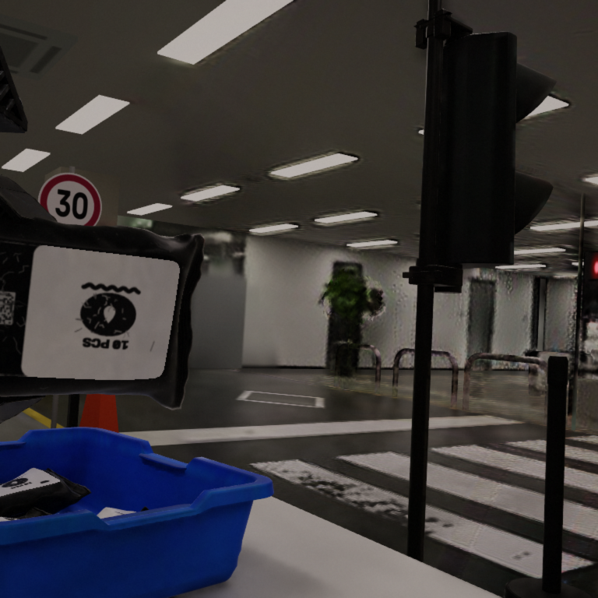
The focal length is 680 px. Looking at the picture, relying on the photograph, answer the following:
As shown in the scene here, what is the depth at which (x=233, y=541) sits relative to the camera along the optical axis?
51.9cm

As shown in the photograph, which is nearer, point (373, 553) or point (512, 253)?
point (373, 553)

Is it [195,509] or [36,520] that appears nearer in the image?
[36,520]

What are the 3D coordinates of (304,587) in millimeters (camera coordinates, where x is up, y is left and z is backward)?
(-225, -4, -528)

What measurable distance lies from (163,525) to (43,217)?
10.22 inches

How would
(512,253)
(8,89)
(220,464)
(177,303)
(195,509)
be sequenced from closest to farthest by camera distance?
(8,89), (177,303), (195,509), (220,464), (512,253)

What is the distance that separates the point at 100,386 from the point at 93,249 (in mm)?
59

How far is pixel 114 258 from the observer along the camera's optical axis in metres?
0.286

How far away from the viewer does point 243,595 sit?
506 mm

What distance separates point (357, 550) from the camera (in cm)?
62.3

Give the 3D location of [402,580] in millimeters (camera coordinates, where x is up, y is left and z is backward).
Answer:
(-231, -85, -555)

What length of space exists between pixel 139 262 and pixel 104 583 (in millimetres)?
261

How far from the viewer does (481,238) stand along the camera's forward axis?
2.042 m

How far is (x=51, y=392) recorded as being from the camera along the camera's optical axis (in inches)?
11.26

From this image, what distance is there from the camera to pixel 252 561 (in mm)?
580

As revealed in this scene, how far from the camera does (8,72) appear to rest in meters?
0.159

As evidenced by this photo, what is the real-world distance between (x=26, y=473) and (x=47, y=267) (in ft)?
1.511
